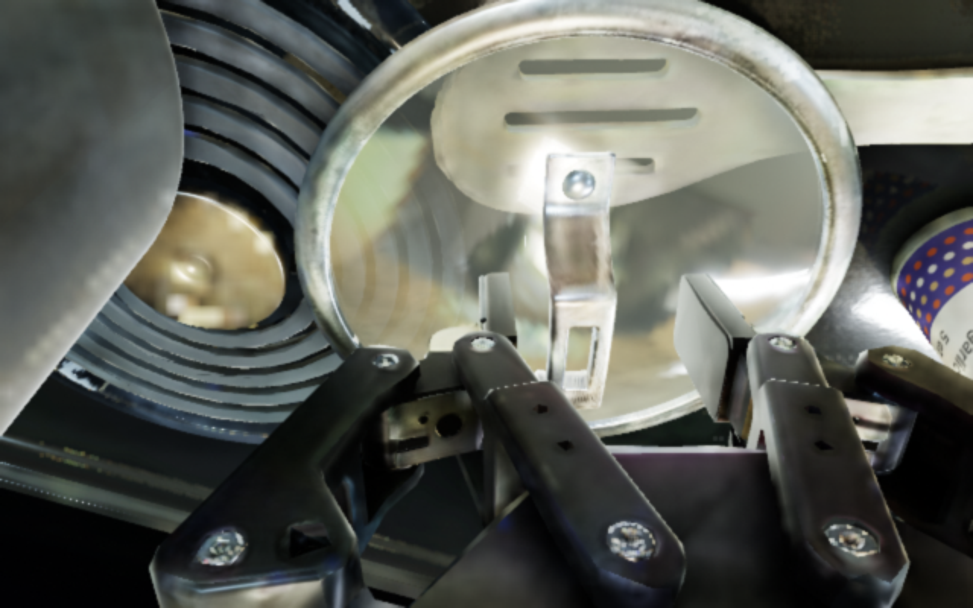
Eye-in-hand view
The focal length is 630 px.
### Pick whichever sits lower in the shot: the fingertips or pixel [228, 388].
pixel [228, 388]

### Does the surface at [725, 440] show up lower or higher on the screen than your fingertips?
lower

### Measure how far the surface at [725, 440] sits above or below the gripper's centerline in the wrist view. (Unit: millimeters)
down by 106 mm

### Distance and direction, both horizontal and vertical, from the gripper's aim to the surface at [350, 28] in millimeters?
left by 67 mm, then up by 68 mm

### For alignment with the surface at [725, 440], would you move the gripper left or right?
right

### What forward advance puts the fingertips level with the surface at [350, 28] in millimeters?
45 mm

